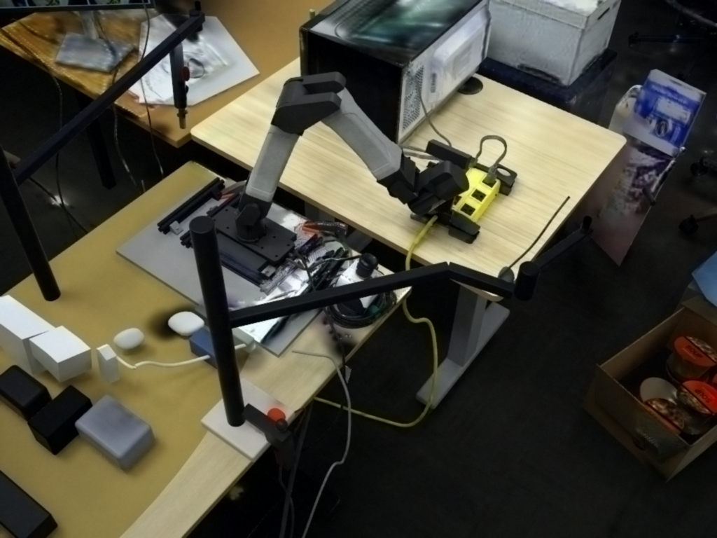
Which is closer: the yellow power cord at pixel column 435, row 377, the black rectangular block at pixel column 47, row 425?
black rectangular block

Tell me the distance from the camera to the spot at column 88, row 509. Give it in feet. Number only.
4.3

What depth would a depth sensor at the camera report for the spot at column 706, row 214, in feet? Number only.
9.6

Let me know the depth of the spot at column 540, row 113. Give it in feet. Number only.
6.8

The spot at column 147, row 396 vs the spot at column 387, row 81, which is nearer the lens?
spot at column 147, row 396

